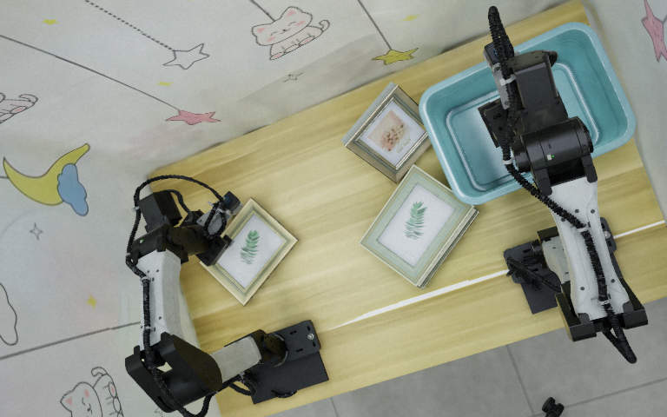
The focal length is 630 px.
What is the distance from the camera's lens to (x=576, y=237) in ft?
2.470

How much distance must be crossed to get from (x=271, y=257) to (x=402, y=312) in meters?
0.303

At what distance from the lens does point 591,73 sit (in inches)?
43.96

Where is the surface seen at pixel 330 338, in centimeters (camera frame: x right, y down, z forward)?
(-0.6, 27.5, 134.3)

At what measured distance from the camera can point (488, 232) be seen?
1.262m

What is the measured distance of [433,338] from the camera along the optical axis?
128.7cm

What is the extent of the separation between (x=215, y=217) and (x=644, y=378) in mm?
1388

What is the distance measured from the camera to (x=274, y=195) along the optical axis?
1379 millimetres

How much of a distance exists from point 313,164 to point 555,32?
1.788 ft

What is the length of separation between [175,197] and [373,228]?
1.565ft

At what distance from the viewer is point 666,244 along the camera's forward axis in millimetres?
1179

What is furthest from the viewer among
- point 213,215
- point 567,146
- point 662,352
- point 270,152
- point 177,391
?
point 662,352

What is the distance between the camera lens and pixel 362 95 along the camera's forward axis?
1.331 m

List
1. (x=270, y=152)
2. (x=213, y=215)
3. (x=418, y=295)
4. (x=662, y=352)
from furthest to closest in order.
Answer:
(x=662, y=352) > (x=270, y=152) > (x=418, y=295) > (x=213, y=215)

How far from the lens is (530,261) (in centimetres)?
122.6

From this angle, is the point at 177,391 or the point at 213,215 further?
the point at 213,215

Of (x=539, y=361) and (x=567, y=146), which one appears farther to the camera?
(x=539, y=361)

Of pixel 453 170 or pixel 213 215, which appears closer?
pixel 453 170

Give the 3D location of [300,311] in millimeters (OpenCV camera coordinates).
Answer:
(-72, 221, 1361)

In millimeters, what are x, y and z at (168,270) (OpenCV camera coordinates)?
(-276, 104, 1061)

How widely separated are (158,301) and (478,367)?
127.0 centimetres

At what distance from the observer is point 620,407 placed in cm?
187.7

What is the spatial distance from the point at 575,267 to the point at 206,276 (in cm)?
87.5
